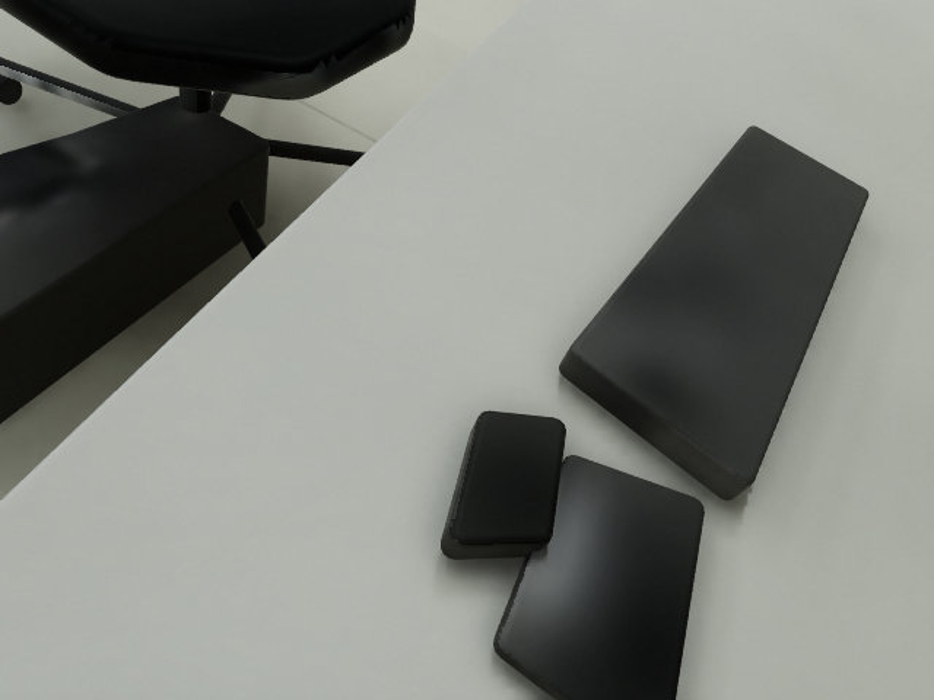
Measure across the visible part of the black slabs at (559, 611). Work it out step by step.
Physical span ≈ 6.9 cm
Opposite edges: (547, 694), (583, 458)
Apparent span = sqrt((583 - 547)^2 + (694 - 458)^2) = 239 px
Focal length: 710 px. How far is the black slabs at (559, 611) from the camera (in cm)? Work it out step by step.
Distance from the camera = focal length * physical span / apparent span = 710 * 6.9 / 239 = 20.5 cm
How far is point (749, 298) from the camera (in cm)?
27.8
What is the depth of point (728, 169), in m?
0.335
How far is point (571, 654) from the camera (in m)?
0.181
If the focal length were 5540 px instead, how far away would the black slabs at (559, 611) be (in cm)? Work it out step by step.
Distance from the camera = focal length * physical span / apparent span = 5540 * 6.9 / 239 = 159.9 cm
